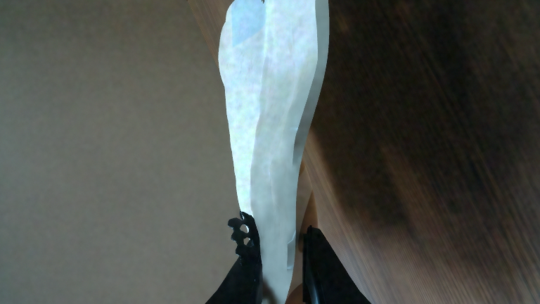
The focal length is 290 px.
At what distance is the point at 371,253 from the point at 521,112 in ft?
0.492

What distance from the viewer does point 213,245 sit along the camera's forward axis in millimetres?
440

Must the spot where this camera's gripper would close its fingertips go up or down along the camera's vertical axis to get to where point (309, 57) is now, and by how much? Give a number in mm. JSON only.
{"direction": "up", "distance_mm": 50}

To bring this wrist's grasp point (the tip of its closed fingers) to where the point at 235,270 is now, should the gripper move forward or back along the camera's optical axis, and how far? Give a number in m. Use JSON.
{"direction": "back", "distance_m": 0.026}

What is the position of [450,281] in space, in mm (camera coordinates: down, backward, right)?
(59, -133, 82)

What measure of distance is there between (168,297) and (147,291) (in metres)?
0.030

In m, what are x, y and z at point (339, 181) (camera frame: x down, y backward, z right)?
(0.020, -0.203, 0.049)

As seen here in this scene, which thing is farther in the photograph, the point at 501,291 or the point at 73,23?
the point at 73,23

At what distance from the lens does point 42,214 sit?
39.9cm

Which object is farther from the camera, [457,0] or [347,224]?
[347,224]

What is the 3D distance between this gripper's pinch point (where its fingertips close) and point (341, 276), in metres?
0.036

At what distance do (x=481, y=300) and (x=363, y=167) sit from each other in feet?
0.252

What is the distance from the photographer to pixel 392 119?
12.5cm

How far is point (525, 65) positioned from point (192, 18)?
51.9cm

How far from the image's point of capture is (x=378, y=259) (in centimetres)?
19.6

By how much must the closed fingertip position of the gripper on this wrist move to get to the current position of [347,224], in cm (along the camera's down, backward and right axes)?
(2.3, -12.4, 5.4)

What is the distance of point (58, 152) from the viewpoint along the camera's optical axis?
1.372 feet

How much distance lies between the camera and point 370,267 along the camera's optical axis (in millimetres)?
214

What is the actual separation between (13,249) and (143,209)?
165mm

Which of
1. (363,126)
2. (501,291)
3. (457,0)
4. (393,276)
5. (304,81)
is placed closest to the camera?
(304,81)

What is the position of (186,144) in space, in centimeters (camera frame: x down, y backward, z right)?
(-1.2, -46.0, -13.1)

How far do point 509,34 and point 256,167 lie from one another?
0.232ft

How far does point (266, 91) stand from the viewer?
0.284 ft

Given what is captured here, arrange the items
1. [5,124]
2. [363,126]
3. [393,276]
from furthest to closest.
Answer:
[5,124] → [393,276] → [363,126]

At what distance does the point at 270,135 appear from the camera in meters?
0.072

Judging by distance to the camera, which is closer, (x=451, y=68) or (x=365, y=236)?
(x=451, y=68)

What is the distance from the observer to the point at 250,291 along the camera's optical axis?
0.204ft
